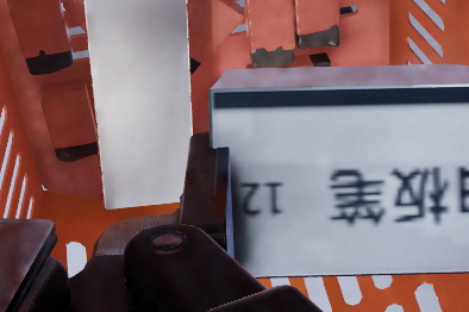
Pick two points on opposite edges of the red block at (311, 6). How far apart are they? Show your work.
Actual size ≈ 2.3 cm
Endpoints: (293, 7), (339, 6)
Size in pixels = sqrt((339 - 293)^2 + (7 - 6)^2) = 46 px
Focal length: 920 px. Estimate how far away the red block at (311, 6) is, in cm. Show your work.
Depth = focal length * actual size / size in pixels = 920 * 2.3 / 46 = 46.0 cm
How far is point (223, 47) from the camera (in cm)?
45.6
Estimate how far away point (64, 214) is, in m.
0.481
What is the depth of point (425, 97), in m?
0.150
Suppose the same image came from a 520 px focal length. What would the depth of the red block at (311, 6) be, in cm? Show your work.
Depth = focal length * actual size / size in pixels = 520 * 2.3 / 46 = 26.0 cm
